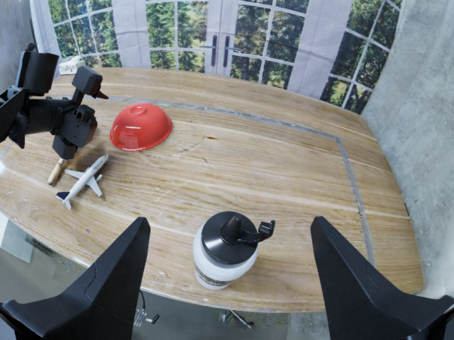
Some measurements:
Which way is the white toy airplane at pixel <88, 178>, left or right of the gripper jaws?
Left.
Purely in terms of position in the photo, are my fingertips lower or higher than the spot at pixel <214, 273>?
Higher.
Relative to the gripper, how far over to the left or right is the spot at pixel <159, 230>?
115 millimetres to the left.
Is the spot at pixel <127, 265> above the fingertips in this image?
No.
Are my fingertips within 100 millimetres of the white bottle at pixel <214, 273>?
Yes.
